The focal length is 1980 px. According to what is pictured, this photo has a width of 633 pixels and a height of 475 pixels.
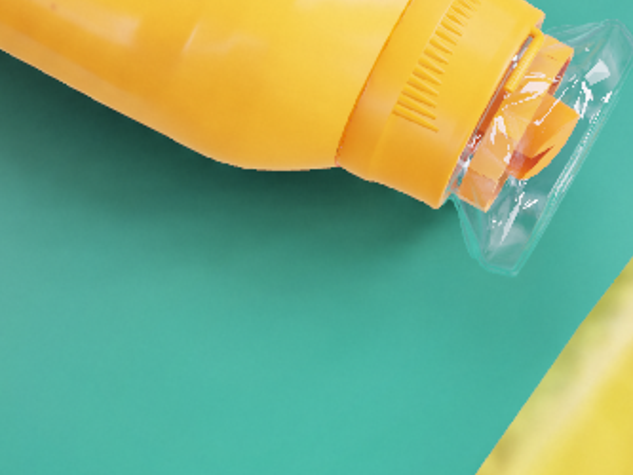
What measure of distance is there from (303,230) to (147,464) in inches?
2.65

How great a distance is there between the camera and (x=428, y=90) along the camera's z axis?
0.424 meters

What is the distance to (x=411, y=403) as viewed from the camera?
46.3 cm

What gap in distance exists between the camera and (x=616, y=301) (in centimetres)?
47.1

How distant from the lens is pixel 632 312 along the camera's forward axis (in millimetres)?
469

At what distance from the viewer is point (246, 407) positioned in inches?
18.18

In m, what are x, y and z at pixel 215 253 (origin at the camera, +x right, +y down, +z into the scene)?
(-0.024, 0.004, 0.473)

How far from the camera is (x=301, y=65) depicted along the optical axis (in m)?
0.420

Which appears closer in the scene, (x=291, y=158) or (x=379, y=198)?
(x=291, y=158)

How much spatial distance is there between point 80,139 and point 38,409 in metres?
0.067

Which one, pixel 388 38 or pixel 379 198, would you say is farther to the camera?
pixel 379 198

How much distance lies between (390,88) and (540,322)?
78mm

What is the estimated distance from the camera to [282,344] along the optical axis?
0.466 m

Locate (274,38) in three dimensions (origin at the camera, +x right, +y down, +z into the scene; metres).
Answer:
(-0.009, -0.042, 0.416)

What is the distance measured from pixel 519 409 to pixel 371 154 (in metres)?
0.073

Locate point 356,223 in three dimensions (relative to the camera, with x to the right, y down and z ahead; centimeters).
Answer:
(1.0, -0.3, 47.6)

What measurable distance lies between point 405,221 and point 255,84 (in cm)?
7.0

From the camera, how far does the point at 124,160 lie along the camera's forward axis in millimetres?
479

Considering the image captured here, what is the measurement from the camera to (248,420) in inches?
18.14

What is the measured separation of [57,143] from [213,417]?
78 millimetres
